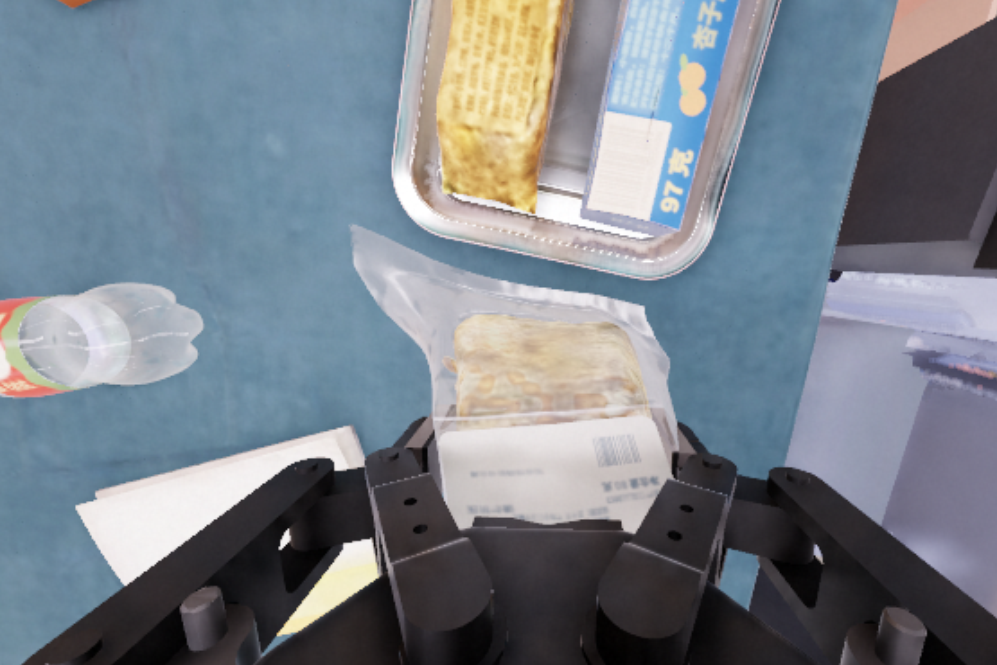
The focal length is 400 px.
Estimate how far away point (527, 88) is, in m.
0.185
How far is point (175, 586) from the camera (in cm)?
6.5
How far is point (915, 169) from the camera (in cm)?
28.9
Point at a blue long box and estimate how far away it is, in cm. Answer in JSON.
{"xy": [667, 22], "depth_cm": 17.6}
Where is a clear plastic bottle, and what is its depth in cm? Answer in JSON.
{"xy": [6, 354], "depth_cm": 21.5}
